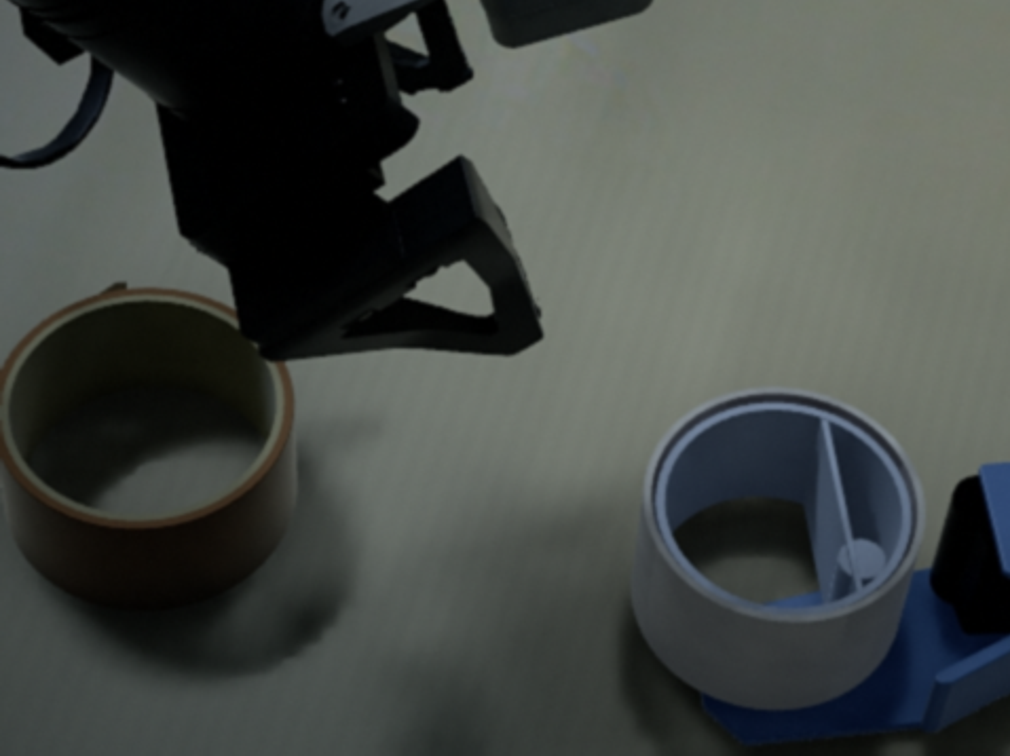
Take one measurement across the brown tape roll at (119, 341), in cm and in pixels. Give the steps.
Physical size ~ 9.6 cm
Edge pixels: (148, 287), (148, 610)
Size in pixels = 610 - 287 = 323 px
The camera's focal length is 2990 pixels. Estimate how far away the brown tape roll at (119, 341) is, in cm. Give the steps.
Depth = focal length * physical size / size in pixels = 2990 * 9.6 / 323 = 88.9 cm
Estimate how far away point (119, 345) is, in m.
0.90
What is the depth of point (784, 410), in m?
0.87
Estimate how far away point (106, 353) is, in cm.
89.8
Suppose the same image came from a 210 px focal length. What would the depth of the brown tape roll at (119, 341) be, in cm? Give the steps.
Depth = focal length * physical size / size in pixels = 210 * 9.6 / 323 = 6.2 cm
